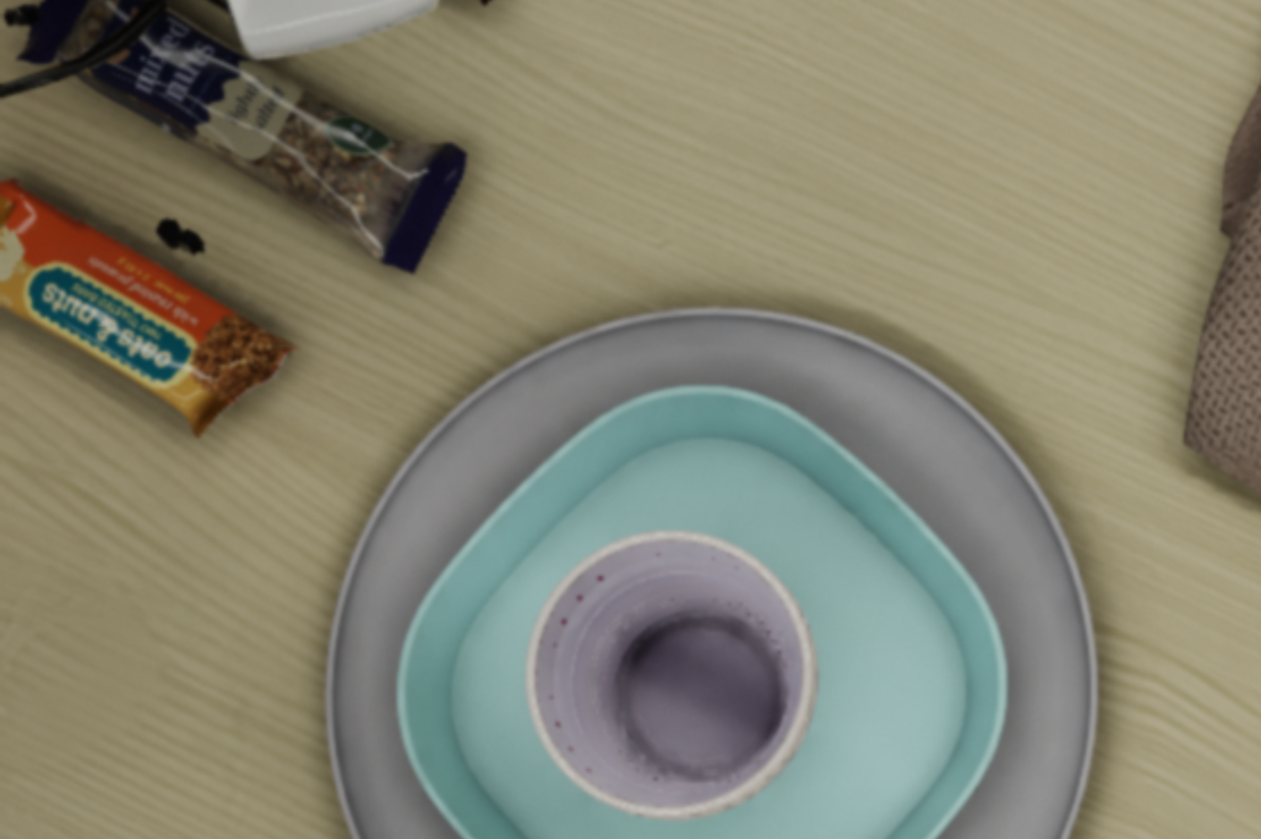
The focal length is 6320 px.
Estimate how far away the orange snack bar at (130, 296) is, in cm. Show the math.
True size ≈ 4.0 cm
Edge pixels: (95, 356), (152, 260)
Size in pixels = √((152 - 95)² + (356 - 260)²) = 112 px
Depth = focal length · true size / size in pixels = 6320 · 4.0 / 112 = 225.7 cm
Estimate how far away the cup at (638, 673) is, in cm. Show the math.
True size ≈ 9.3 cm
Edge pixels: (524, 673), (814, 673)
Size in pixels = 814 - 524 = 290 px
Depth = focal length · true size / size in pixels = 6320 · 9.3 / 290 = 202.7 cm
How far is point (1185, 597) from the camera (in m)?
2.170
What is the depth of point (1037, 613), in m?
2.165
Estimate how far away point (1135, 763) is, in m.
2.164
